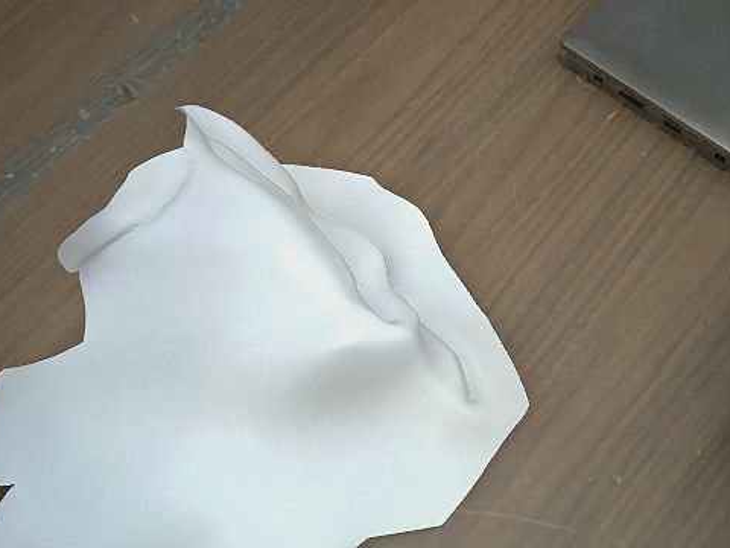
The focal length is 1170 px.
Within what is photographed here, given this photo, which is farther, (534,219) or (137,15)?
(137,15)

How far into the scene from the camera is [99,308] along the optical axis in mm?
443

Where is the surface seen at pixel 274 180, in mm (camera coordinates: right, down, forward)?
(-36, -37, 466)

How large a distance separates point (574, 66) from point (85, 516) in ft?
0.977

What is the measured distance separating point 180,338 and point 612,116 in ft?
0.758

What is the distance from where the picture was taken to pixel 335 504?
1.409ft

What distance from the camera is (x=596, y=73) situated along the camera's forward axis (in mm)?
537

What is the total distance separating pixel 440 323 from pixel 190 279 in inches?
3.97

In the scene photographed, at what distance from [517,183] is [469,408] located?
12.8 cm

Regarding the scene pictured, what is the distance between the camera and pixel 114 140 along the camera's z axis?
0.540m

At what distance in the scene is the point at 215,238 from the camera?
42.1 centimetres

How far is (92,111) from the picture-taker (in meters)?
0.550

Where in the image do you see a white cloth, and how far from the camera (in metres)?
(306, 422), 0.422 metres

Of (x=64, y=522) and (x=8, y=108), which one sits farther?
(x=8, y=108)

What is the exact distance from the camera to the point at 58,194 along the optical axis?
20.67 inches

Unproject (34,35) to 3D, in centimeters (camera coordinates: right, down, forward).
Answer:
(-16.3, -11.7, 57.8)

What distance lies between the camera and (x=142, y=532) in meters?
0.422

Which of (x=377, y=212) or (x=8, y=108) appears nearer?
(x=377, y=212)
